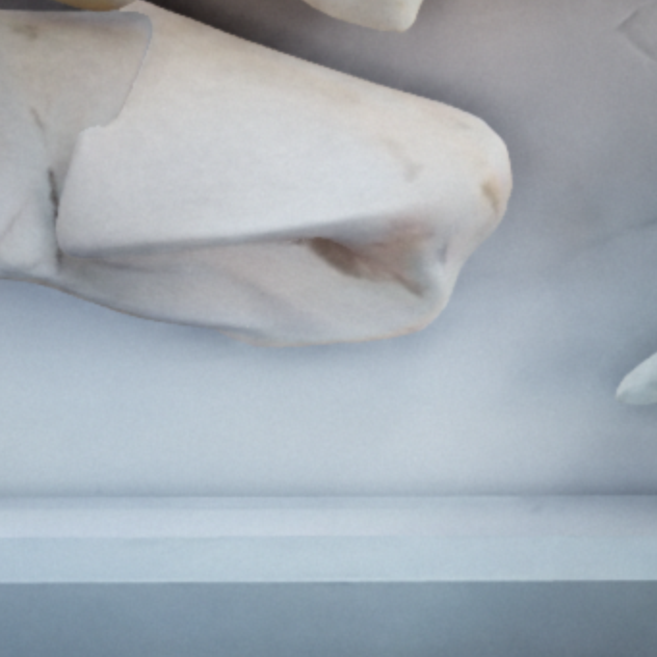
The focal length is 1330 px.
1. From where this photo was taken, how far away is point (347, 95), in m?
0.344 metres.
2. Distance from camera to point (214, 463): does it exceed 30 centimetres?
Yep.
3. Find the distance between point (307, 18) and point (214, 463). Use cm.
15.1 centimetres.
